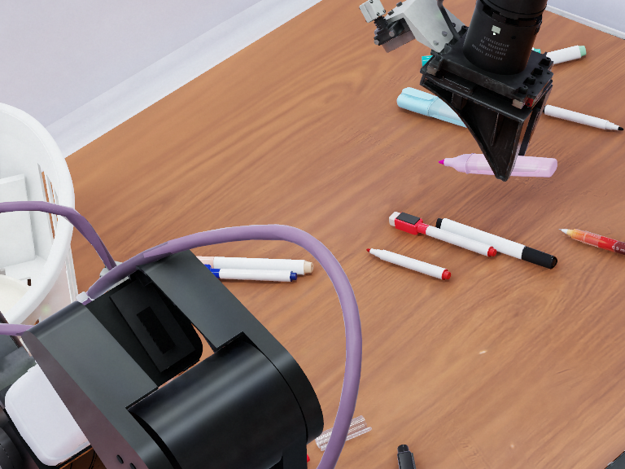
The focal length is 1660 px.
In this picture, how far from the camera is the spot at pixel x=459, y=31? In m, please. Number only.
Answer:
1.46
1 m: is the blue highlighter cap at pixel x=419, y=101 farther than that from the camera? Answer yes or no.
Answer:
Yes
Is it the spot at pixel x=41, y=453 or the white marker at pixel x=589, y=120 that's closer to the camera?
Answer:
spot at pixel x=41, y=453
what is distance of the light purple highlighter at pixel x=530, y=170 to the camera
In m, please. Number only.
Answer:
1.46
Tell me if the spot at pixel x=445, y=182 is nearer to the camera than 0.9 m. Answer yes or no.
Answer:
No
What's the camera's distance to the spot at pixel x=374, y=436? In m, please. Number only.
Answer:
1.33
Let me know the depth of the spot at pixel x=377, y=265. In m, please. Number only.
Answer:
1.50
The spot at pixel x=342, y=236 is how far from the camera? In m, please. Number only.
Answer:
1.54
